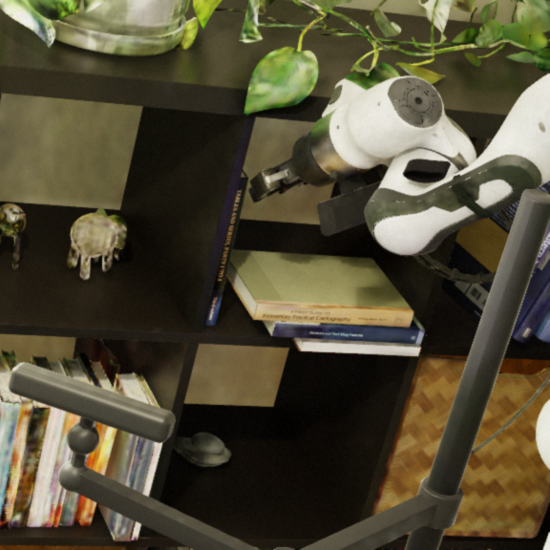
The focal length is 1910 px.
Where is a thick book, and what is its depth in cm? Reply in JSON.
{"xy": [360, 284], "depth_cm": 279.0}
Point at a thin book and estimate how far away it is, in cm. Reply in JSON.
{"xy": [348, 347], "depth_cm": 273.0}
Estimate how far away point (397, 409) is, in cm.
285.6
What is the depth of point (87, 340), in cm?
299.0
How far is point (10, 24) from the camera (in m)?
2.54
